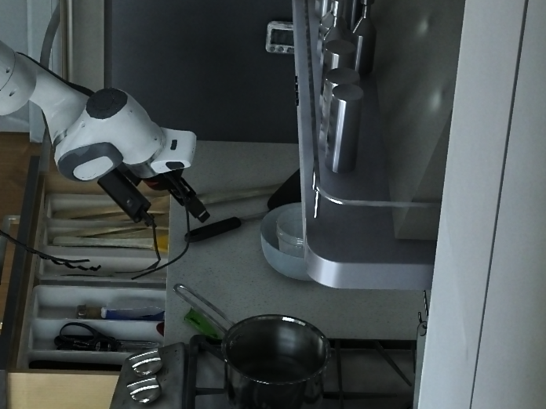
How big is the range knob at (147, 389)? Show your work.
Real size ≈ 5.3 cm
Edges: (130, 395), (160, 385)
Size in pixels = √((160 − 130)² + (395 − 385)²) = 32 px
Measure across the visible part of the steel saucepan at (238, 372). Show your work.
Real size ≈ 15.3 cm
Edges: (229, 404), (256, 315)
Size in pixels = √((256 − 229)² + (404 − 315)²) = 93 px
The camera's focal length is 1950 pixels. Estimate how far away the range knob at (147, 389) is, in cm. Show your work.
Distance from the camera = focal length × real size ÷ size in pixels = 1950 × 5.3 ÷ 32 = 323.0 cm
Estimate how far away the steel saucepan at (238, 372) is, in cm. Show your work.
Distance from the camera = focal length × real size ÷ size in pixels = 1950 × 15.3 ÷ 93 = 320.8 cm
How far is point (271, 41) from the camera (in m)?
3.714
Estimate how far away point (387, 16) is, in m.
2.608
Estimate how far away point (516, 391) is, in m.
1.640
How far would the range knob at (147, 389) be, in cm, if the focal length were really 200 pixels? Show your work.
Distance from the camera = focal length × real size ÷ size in pixels = 200 × 5.3 ÷ 32 = 33.1 cm
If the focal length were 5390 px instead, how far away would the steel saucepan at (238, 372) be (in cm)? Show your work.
Distance from the camera = focal length × real size ÷ size in pixels = 5390 × 15.3 ÷ 93 = 886.7 cm
